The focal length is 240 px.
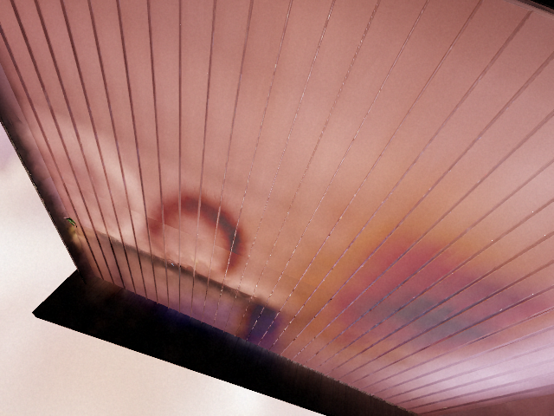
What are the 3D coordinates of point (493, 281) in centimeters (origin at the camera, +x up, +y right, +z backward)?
(-32.6, 96.6, -106.1)

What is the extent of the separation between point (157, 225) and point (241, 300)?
809mm

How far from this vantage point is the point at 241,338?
2.230 metres

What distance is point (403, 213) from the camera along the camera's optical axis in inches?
38.55

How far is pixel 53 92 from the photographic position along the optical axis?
1090 mm

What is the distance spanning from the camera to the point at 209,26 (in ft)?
2.503

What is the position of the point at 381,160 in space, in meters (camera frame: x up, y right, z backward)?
(0.173, 0.383, -0.873)

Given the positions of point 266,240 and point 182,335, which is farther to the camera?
point 182,335

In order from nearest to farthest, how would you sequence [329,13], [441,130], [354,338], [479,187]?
[329,13] < [441,130] < [479,187] < [354,338]

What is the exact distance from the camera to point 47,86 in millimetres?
1078

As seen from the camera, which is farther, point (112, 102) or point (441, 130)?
point (112, 102)

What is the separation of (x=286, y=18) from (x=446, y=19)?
0.419m

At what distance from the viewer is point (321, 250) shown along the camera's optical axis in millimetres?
1240

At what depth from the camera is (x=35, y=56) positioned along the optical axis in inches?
39.48

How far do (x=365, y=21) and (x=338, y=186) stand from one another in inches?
21.23

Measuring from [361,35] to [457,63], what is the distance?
10.78 inches

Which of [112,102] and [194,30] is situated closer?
[194,30]

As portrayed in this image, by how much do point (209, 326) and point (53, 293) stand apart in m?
1.370

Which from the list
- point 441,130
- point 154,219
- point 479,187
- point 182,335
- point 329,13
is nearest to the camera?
point 329,13

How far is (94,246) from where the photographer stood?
1904mm

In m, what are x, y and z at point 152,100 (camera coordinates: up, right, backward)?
(0.439, -0.511, -0.979)

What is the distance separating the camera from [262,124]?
2.990 ft

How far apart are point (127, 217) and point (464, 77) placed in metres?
1.771
